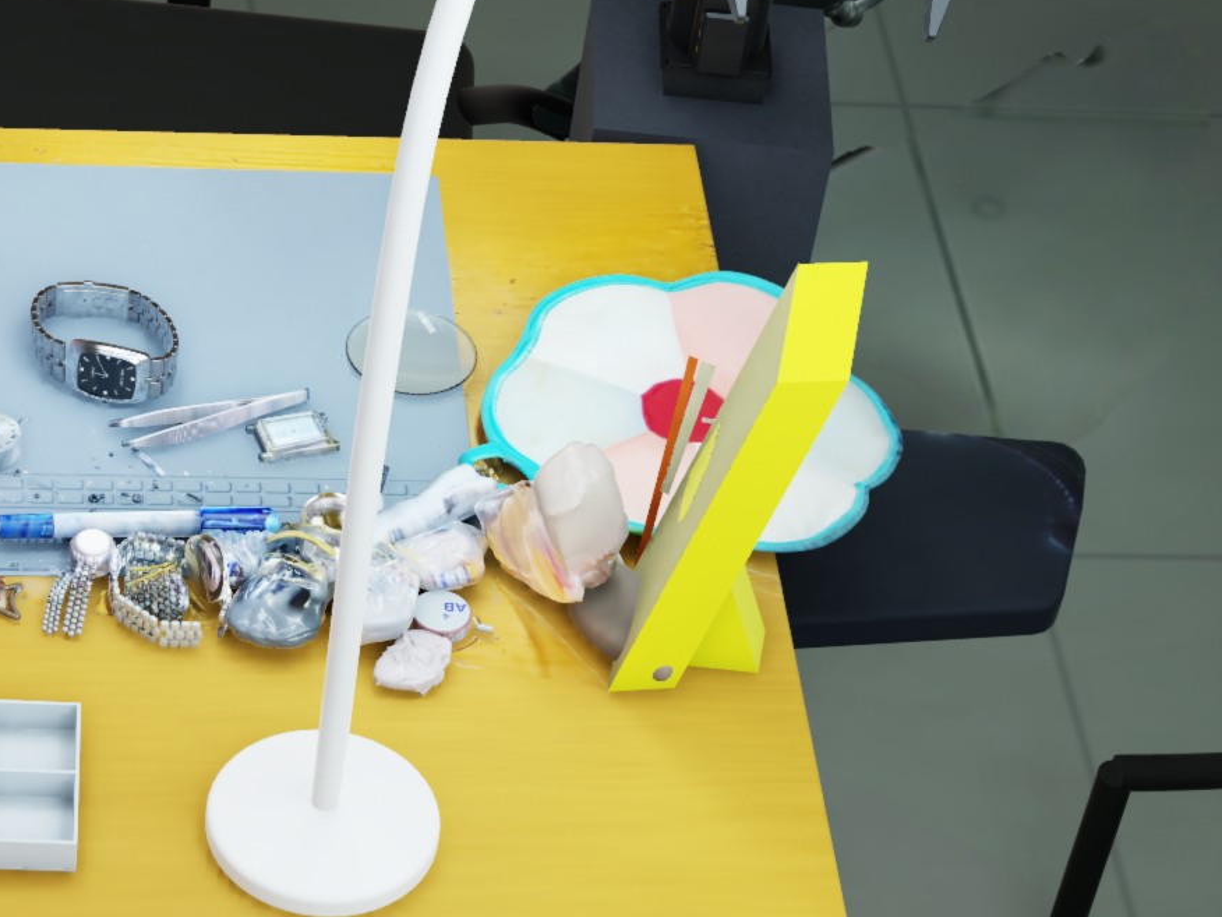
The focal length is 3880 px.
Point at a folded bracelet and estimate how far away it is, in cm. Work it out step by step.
Location: (179, 592)
Edges: (124, 591), (188, 591)
Apparent size = 188 − 124 = 64 px
Real size ≈ 3.1 cm
Depth = focal length × real size ÷ apparent size = 3880 × 3.1 ÷ 64 = 187.9 cm
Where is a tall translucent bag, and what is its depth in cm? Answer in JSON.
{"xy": [574, 496], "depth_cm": 185.1}
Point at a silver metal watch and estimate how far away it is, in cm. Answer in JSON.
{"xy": [133, 369], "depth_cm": 199.6}
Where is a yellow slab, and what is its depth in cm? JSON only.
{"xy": [772, 412], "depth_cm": 176.4}
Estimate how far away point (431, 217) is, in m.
2.152
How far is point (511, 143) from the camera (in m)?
2.209
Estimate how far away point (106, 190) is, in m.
2.135
